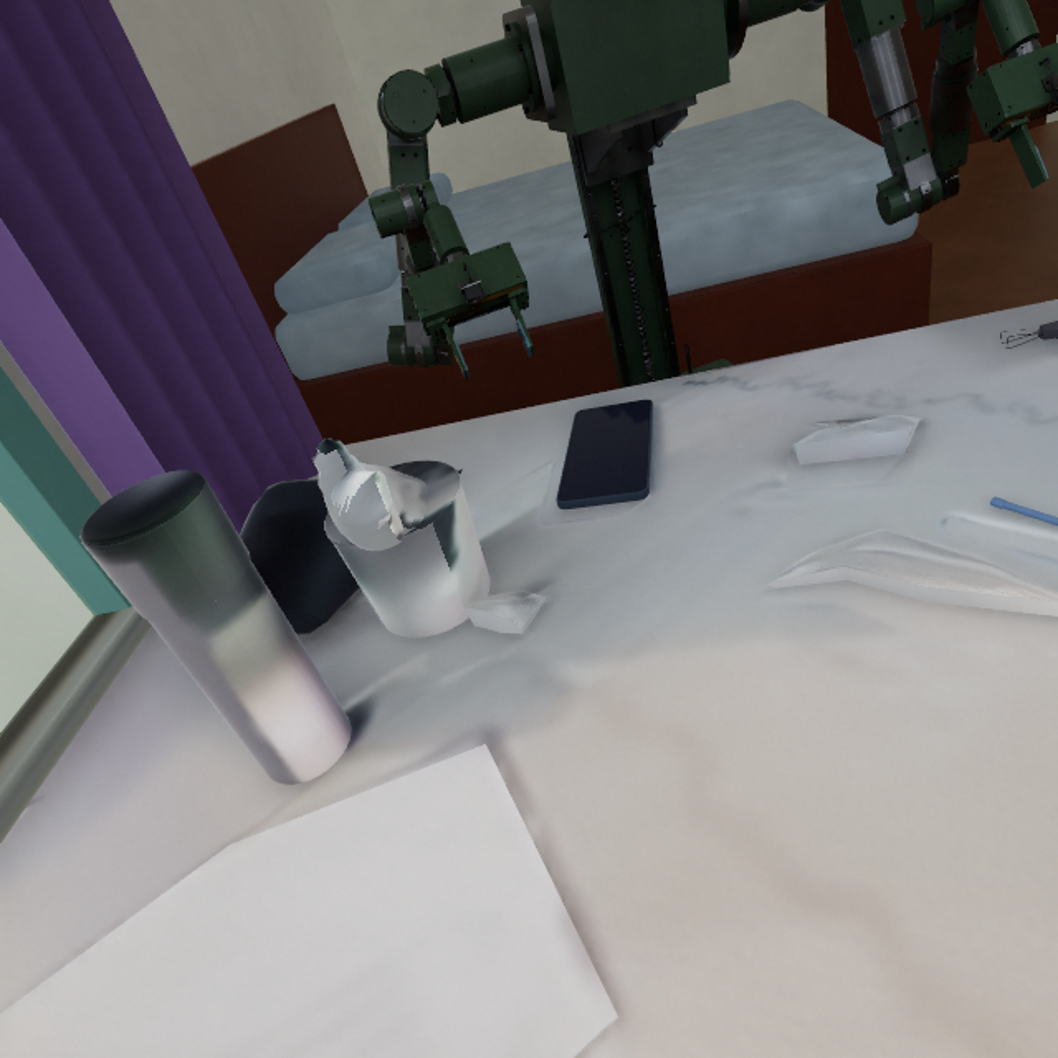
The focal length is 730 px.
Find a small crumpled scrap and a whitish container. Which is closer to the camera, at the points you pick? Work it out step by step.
Small crumpled scrap: pixel (509, 607), depth ≈ 53.3 cm
Whitish container: pixel (377, 528), depth ≈ 43.5 cm
Depths: 43.5 < 53.3
Closer: whitish container
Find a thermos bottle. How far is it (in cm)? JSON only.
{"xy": [195, 562], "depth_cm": 37.5}
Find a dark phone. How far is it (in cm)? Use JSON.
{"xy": [614, 471], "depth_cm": 65.2}
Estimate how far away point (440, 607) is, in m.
0.538
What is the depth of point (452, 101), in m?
1.133
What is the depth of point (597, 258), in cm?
153.4
